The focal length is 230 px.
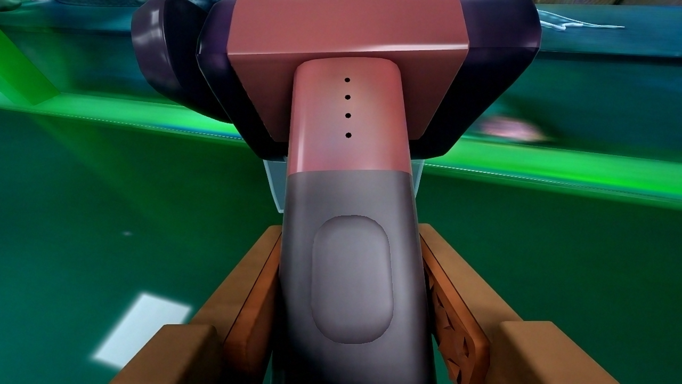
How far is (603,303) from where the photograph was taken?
157 millimetres

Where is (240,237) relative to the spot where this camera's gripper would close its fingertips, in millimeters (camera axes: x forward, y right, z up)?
(133, -91, -24)

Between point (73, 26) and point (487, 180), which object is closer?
point (487, 180)

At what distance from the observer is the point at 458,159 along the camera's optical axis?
251mm

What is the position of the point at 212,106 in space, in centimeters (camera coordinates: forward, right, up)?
(9.4, -5.3, 3.5)

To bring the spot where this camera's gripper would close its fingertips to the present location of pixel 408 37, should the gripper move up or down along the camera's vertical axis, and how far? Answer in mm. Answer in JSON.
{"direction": "up", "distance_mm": 55}

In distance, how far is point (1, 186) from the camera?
24.9cm

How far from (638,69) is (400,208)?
0.71 metres

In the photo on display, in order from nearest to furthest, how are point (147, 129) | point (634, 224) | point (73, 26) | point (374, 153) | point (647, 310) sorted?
1. point (374, 153)
2. point (647, 310)
3. point (634, 224)
4. point (147, 129)
5. point (73, 26)

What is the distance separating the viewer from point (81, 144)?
296 mm

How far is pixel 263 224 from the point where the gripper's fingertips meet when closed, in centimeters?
16.0

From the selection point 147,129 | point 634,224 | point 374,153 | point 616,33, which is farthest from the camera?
point 616,33

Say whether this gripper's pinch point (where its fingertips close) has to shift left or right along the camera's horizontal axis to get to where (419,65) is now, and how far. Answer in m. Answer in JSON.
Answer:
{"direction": "right", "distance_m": 0.019}

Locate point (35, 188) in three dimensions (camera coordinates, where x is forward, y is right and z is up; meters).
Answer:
(0.246, -0.330, 0.004)

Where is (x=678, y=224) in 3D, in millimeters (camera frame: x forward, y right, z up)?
(196, 291, -28)

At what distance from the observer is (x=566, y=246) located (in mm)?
185

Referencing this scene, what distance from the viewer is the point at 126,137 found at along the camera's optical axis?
30.5 cm

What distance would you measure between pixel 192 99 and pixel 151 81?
0.01 m

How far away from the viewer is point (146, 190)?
0.24 m

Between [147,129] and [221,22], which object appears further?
[147,129]

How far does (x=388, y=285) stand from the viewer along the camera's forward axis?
0.133 feet

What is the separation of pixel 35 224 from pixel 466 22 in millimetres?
363

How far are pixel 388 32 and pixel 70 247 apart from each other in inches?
11.65

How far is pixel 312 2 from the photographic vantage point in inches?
2.43

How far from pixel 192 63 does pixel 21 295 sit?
0.24 m

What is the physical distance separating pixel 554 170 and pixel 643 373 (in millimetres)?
170

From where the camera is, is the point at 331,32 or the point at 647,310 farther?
the point at 647,310
